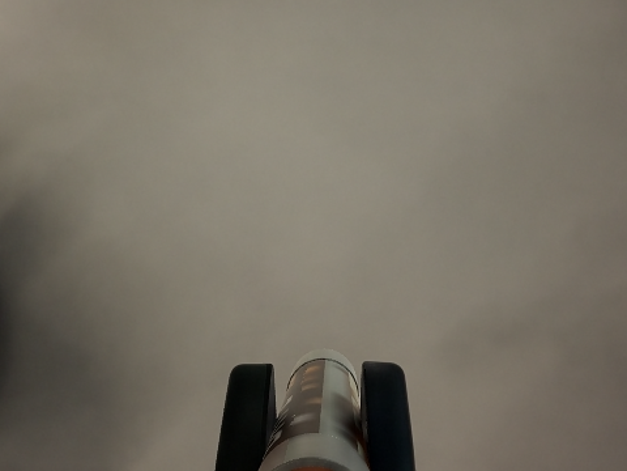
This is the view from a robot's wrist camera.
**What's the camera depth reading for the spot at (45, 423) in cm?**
25.9 cm

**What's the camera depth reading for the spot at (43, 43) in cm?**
23.6 cm

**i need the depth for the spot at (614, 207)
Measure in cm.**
24.9 cm

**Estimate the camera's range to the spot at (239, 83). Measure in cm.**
23.9 cm

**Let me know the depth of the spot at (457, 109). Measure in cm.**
24.2 cm

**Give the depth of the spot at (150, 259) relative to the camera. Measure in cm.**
24.9 cm

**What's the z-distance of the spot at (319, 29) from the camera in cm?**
23.7 cm

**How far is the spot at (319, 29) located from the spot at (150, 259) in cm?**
10.9 cm

